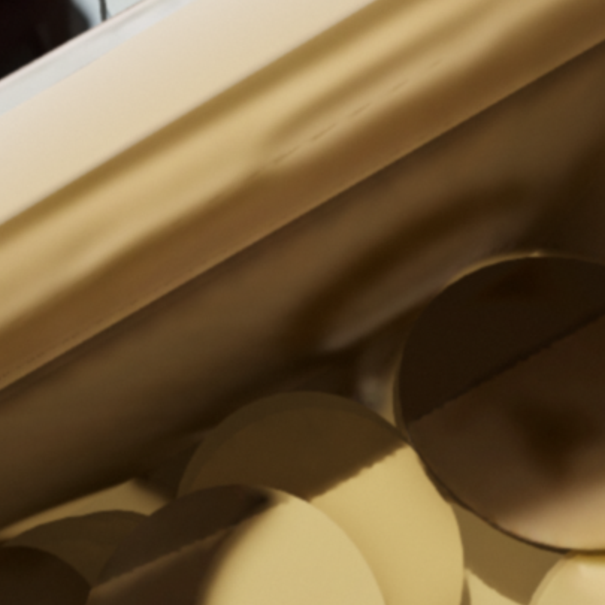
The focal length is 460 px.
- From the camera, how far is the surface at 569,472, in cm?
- approximately 7.7 cm
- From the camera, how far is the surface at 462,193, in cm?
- approximately 7.3 cm
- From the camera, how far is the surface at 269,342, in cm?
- approximately 8.3 cm
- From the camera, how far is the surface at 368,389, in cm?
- approximately 11.9 cm
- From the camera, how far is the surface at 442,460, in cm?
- approximately 8.1 cm
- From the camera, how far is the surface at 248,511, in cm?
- approximately 8.1 cm
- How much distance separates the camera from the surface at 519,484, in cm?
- approximately 7.7 cm
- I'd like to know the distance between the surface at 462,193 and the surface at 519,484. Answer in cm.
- approximately 4.9 cm
